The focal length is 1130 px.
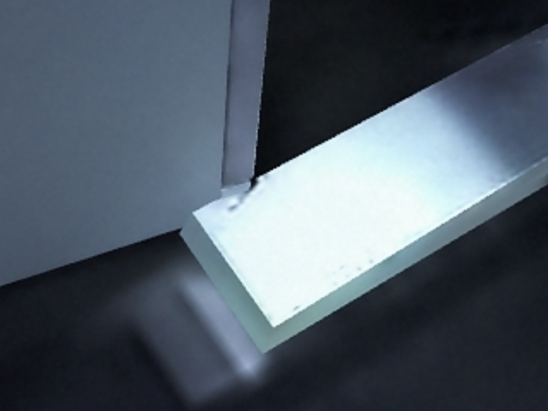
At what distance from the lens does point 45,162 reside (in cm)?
54.4

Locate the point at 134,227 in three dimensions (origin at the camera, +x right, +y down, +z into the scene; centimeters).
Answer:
(-7.6, 1.2, 62.7)

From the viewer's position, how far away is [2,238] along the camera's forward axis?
0.58 m

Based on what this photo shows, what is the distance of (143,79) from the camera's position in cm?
52.1

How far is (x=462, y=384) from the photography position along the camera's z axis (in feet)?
2.06

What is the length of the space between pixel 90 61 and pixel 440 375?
0.27 metres

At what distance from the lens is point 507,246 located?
2.218 ft

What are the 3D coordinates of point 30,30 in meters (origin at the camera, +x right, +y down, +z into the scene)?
(-0.099, -0.071, 0.464)

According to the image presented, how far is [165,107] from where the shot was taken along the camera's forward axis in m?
0.55

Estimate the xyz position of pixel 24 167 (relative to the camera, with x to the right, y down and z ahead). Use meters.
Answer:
(-0.117, -0.018, 0.541)

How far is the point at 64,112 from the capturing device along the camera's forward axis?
0.52 m

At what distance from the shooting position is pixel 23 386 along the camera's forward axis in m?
0.61

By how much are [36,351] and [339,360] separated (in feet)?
0.54

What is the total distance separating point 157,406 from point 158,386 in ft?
0.04

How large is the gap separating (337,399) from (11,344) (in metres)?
0.18

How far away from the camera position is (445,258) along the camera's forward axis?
66.9 centimetres
